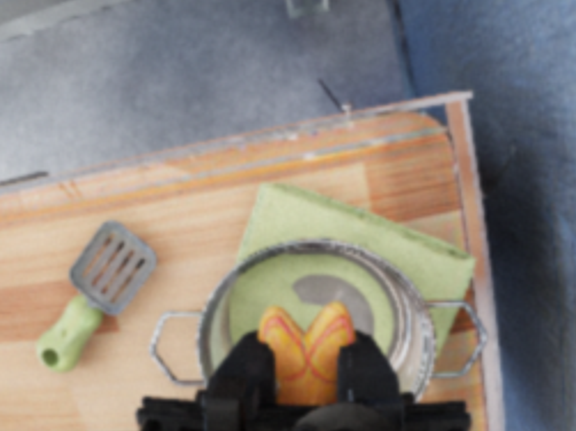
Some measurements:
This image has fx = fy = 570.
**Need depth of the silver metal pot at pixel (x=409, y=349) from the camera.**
Roughly 25.7 centimeters.

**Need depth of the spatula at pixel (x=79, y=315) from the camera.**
Roughly 26.2 centimeters.

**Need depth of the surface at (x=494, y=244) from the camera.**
Roughly 46.1 centimeters.

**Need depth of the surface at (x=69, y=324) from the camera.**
Roughly 26.4 centimeters.

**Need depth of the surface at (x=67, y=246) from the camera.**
Roughly 27.4 centimeters.

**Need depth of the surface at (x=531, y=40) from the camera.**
Roughly 27.7 centimeters.

